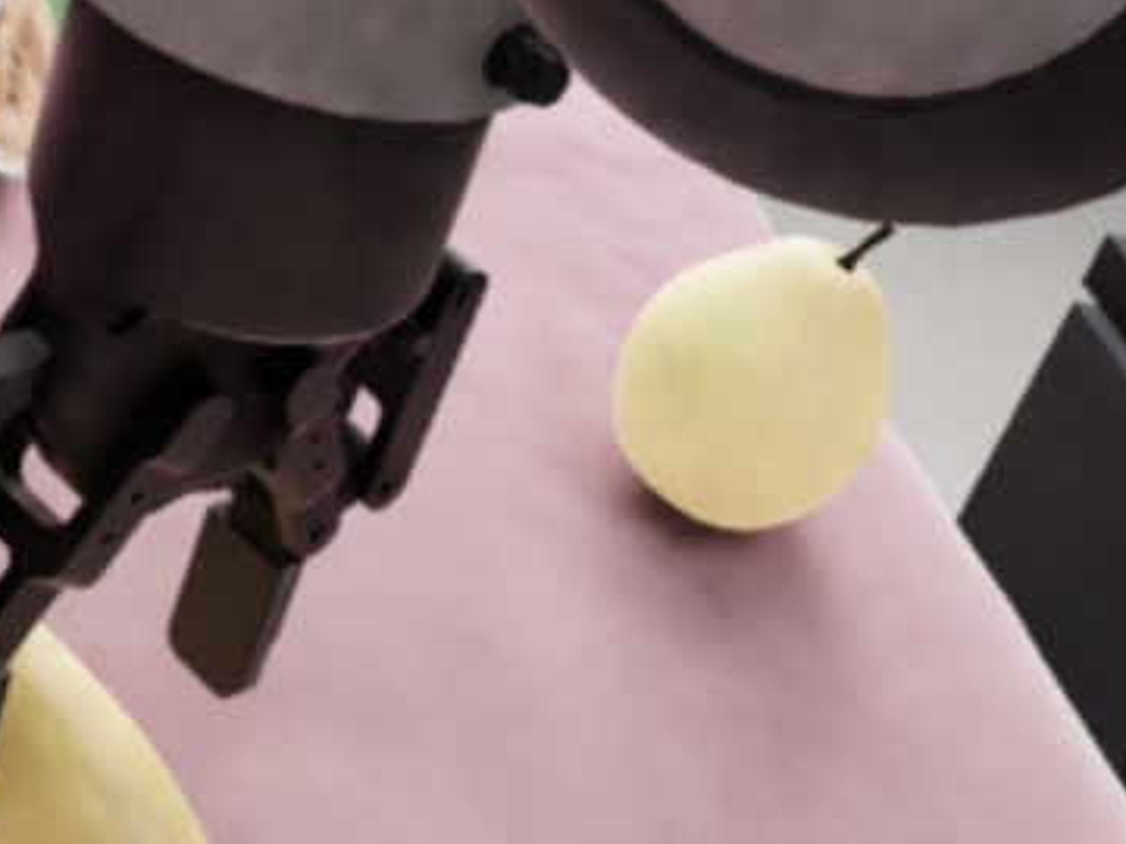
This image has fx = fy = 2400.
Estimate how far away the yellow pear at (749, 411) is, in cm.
64.3
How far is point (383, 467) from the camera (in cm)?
48.7
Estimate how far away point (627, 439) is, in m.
0.65
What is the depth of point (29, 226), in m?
0.69
